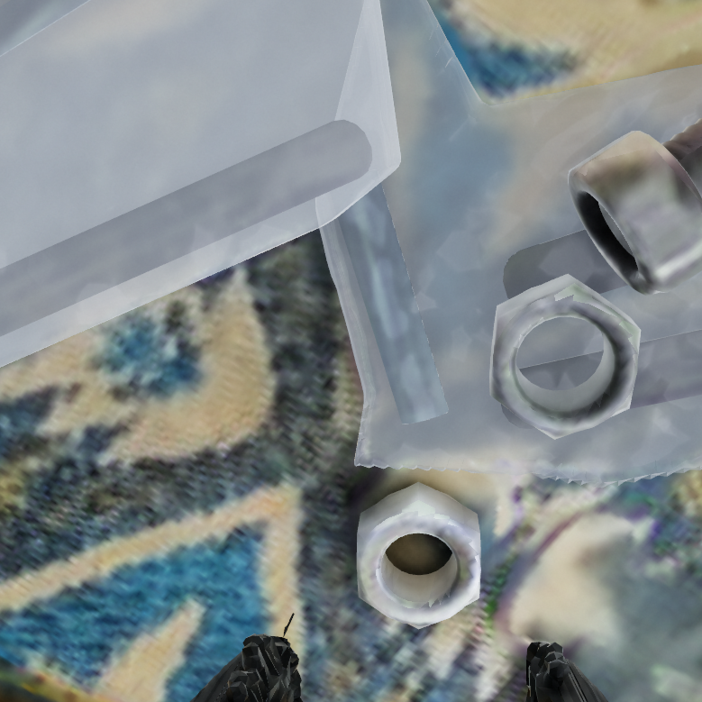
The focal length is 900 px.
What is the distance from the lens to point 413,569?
120mm

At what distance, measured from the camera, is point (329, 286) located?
11.3 cm

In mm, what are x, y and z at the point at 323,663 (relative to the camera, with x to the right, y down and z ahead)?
(-4, 44, 124)

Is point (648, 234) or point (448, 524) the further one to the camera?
point (448, 524)

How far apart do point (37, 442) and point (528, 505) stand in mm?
65

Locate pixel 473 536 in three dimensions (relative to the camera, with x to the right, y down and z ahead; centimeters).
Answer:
(1.5, 2.3, 10.9)

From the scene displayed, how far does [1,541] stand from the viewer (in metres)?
0.12

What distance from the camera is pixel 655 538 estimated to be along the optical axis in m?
0.12

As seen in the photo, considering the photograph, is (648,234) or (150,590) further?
(150,590)

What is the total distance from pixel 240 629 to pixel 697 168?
0.274 ft

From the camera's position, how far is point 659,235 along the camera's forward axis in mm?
86

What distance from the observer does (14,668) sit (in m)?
0.13

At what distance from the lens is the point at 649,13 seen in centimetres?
10.3

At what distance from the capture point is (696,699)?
0.12 metres

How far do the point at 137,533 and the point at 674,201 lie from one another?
0.08 metres
